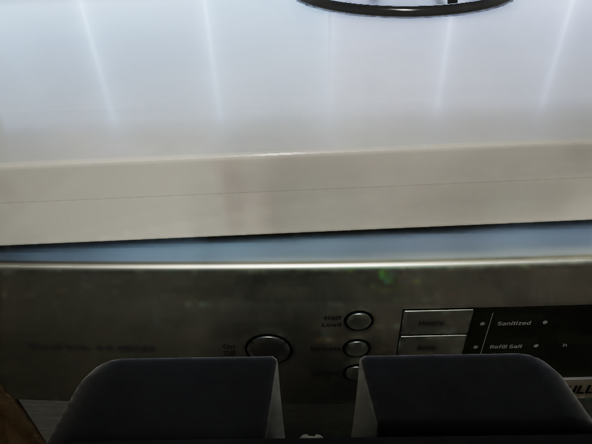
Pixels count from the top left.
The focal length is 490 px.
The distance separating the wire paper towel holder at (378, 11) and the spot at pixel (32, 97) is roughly 204 millimetres.
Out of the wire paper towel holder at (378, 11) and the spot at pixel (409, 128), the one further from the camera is the wire paper towel holder at (378, 11).
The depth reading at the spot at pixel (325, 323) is 219 millimetres.
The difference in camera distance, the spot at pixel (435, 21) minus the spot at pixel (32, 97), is 74 millimetres.
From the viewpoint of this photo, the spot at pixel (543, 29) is 280 millimetres away.
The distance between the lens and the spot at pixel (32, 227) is 195 millimetres.
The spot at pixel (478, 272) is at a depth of 200 millimetres.
